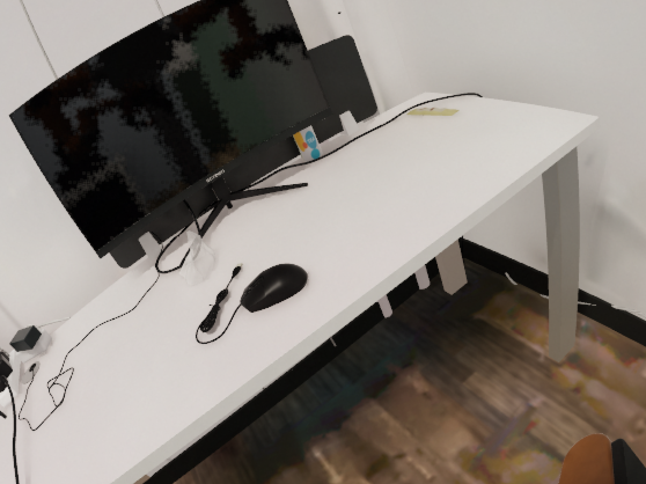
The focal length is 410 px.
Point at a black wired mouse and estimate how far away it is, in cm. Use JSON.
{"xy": [266, 283], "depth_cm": 59.3}
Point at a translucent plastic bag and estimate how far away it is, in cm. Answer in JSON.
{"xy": [200, 266], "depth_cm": 72.4}
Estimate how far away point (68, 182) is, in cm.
64.6
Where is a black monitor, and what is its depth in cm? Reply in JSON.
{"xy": [131, 148], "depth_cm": 69.7}
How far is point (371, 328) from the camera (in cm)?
158.8
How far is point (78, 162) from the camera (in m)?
0.64
